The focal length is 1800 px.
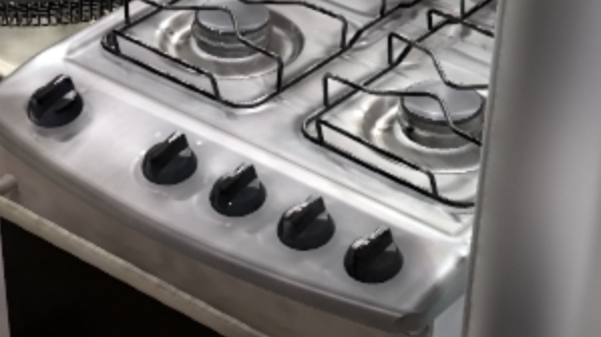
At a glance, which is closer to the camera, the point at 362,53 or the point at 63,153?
the point at 63,153

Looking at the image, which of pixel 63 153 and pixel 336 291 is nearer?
pixel 336 291

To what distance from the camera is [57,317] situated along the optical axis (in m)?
1.748

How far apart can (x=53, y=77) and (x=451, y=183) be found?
398 millimetres

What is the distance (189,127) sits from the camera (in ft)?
5.306

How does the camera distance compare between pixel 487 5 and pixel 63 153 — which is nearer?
pixel 63 153

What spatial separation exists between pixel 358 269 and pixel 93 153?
0.294 metres

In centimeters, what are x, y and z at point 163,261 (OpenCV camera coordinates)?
(-12.2, 8.3, 160.2)

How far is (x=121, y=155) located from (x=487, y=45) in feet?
1.283

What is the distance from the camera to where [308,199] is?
1495 millimetres

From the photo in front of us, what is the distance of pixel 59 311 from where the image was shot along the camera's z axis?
1741 mm

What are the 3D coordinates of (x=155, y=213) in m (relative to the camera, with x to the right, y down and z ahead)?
(-0.124, 0.039, 1.537)

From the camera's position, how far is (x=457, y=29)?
1.778m

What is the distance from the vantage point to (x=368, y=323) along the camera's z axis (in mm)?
1441

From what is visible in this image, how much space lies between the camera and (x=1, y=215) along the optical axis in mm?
1659

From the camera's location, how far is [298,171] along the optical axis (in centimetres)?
156.2

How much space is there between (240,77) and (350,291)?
337mm

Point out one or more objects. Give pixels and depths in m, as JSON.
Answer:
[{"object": "stove grate", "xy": [475, 9], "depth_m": 1.798}, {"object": "stove knob", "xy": [232, 187], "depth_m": 1.517}]
